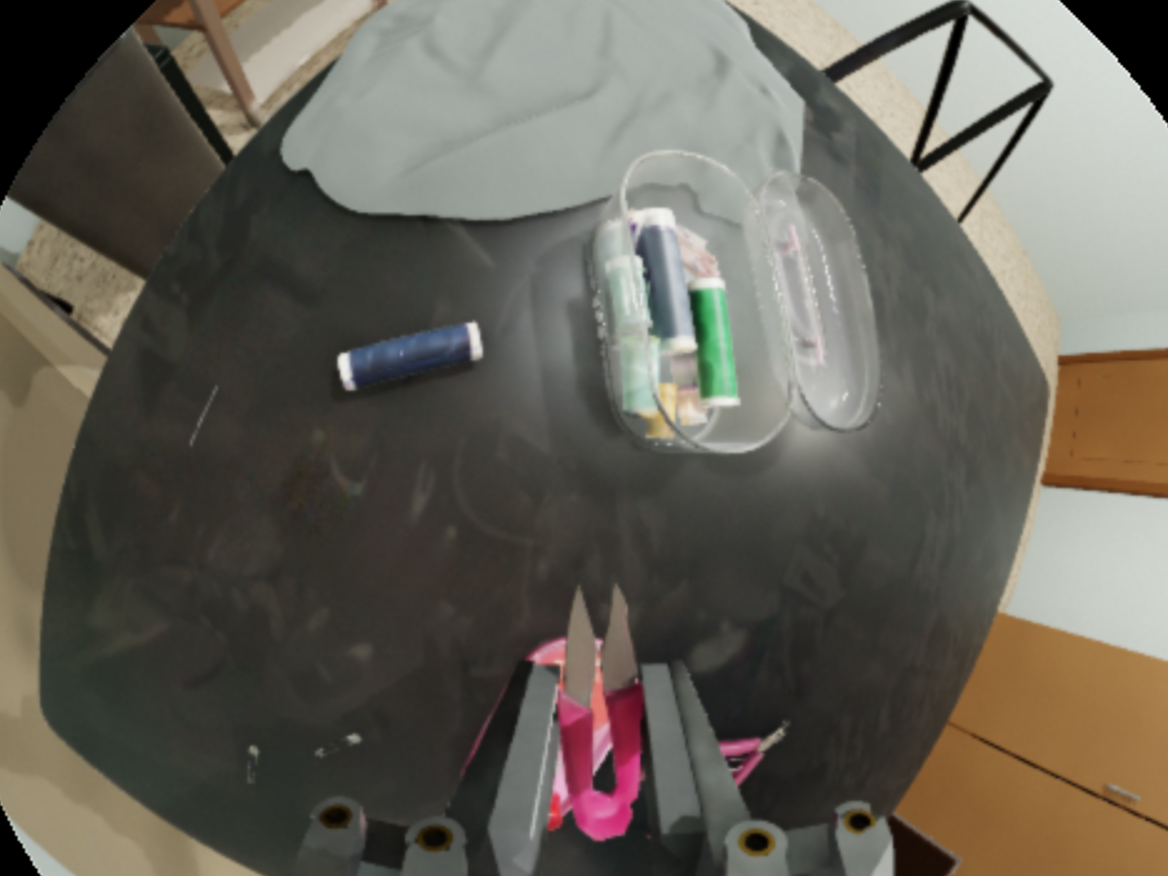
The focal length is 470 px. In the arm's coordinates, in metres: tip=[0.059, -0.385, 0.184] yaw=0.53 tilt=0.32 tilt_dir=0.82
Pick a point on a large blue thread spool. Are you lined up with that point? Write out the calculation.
Large blue thread spool: pixel (664, 279)
Going straight down, the gripper lands at: (544, 603)
Gap right in the picture ≈ 0.044 m
Gap up in the picture ≈ 0.143 m
Picture right, in the arm's axes = (cos(yaw), sin(yaw)) = (cos(0.53), sin(0.53)) = (0.863, 0.506)
Picture up, in the arm's axes = (-sin(yaw), cos(yaw)) = (-0.506, 0.863)
Move = gap right × picture right + gap up × picture up = 0.044 × (0.863, 0.506) + 0.143 × (-0.506, 0.863) = (-0.034, 0.146) m
Target = tip + move = (0.059, -0.385) + (-0.034, 0.146) = (0.025, -0.239) m
Distance to move = √((-0.034)² + 0.146²) = 0.150 m
Lined up (within 0.02 m)? 0.150 ≥ 0.02, so no
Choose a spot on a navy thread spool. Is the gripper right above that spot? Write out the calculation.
Navy thread spool: pixel (373, 361)
Going straight down, the gripper lands at: (544, 603)
Gap right in the picture ≈ -0.073 m
Gap up in the picture ≈ 0.107 m
Picture right, in the arm's axes = (cos(yaw), sin(yaw)) = (cos(0.53), sin(0.53)) = (0.863, 0.506)
Picture up, in the arm's axes = (-sin(yaw), cos(yaw)) = (-0.506, 0.863)
Move = gap right × picture right + gap up × picture up = -0.073 × (0.863, 0.506) + 0.107 × (-0.506, 0.863) = (-0.117, 0.055) m
Target = tip + move = (0.059, -0.385) + (-0.117, 0.055) = (-0.058, -0.330) m
Distance to move = √((-0.117)² + 0.055²) = 0.129 m
Lined up (within 0.02 m)? 0.129 ≥ 0.02, so no
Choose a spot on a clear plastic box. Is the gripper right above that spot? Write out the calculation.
Clear plastic box: pixel (794, 229)
Going straight down, the gripper lands at: (544, 603)
Gap right in the picture ≈ 0.114 m
Gap up in the picture ≈ 0.183 m
Picture right, in the arm's axes = (cos(yaw), sin(yaw)) = (cos(0.53), sin(0.53)) = (0.863, 0.506)
Picture up, in the arm's axes = (-sin(yaw), cos(yaw)) = (-0.506, 0.863)
Move = gap right × picture right + gap up × picture up = 0.114 × (0.863, 0.506) + 0.183 × (-0.506, 0.863) = (0.006, 0.216) m
Target = tip + move = (0.059, -0.385) + (0.006, 0.216) = (0.065, -0.169) m
Distance to move = √(0.006² + 0.216²) = 0.216 m
Lined up (within 0.02 m)? 0.216 ≥ 0.02, so no
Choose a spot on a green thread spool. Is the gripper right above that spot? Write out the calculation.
Green thread spool: pixel (714, 361)
Going straight down, the gripper lands at: (544, 603)
Gap right in the picture ≈ 0.069 m
Gap up in the picture ≈ 0.109 m
Picture right, in the arm's axes = (cos(yaw), sin(yaw)) = (cos(0.53), sin(0.53)) = (0.863, 0.506)
Picture up, in the arm's axes = (-sin(yaw), cos(yaw)) = (-0.506, 0.863)
Move = gap right × picture right + gap up × picture up = 0.069 × (0.863, 0.506) + 0.109 × (-0.506, 0.863) = (0.004, 0.129) m
Target = tip + move = (0.059, -0.385) + (0.004, 0.129) = (0.063, -0.256) m
Distance to move = √(0.004² + 0.129²) = 0.129 m
Lined up (within 0.02 m)? 0.129 ≥ 0.02, so no
